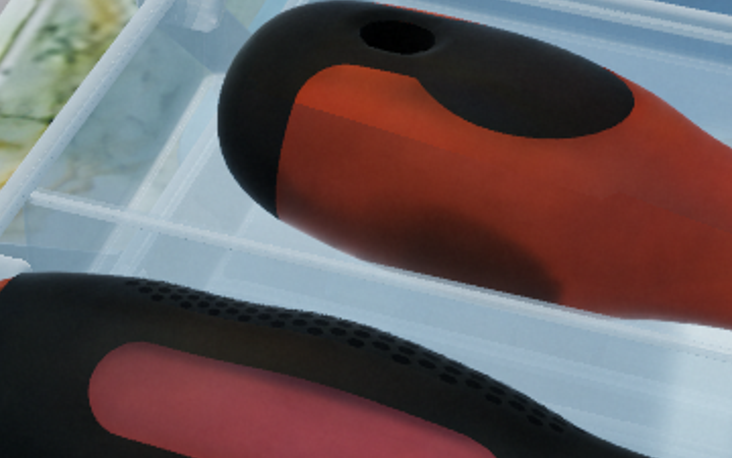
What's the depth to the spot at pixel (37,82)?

481 mm

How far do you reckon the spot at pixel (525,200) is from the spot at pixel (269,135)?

31 mm

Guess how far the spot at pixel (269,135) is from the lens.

237 mm

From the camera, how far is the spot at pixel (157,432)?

192 mm

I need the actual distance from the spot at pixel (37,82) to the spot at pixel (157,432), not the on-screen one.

299 mm

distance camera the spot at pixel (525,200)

228 mm

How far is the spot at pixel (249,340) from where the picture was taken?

195 mm

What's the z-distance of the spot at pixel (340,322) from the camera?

200 mm

